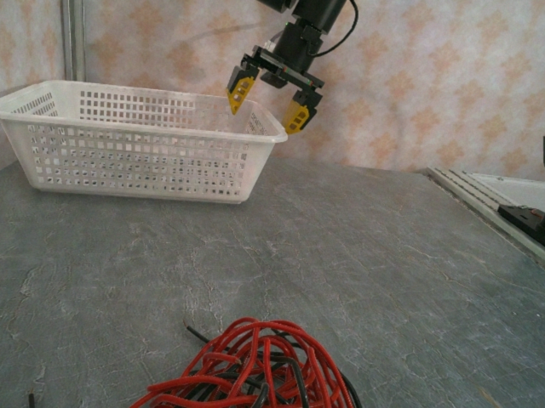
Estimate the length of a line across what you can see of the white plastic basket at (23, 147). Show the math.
Real size ≈ 30.1 cm
Edges: (6, 132), (271, 150)
Size in pixels = √((271 - 6)² + (150 - 132)²) = 266 px
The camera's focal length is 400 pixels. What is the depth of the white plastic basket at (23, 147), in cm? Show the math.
Depth = focal length · real size / size in pixels = 400 · 30.1 / 266 = 45.3 cm
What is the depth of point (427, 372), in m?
0.30
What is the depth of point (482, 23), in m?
0.74
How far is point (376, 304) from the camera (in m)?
0.37
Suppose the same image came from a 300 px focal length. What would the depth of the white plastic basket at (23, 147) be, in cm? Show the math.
Depth = focal length · real size / size in pixels = 300 · 30.1 / 266 = 33.9 cm
